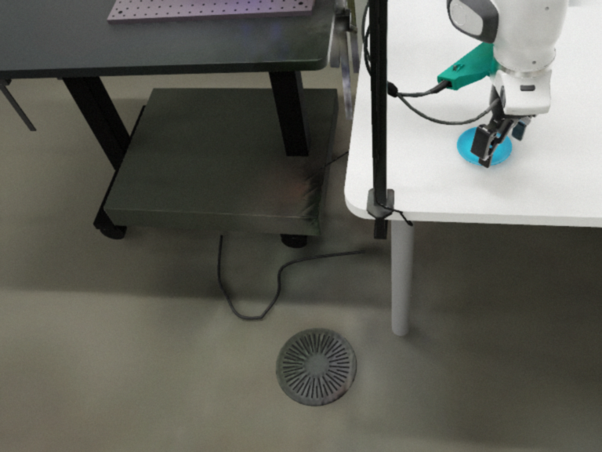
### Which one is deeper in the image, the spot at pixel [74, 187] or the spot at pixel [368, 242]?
spot at pixel [74, 187]

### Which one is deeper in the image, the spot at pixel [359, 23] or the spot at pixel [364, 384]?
spot at pixel [359, 23]

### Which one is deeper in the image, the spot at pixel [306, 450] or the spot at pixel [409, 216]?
spot at pixel [306, 450]

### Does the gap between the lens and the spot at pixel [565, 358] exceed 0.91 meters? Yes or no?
yes

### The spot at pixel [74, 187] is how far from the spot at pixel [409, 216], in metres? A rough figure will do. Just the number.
1.5

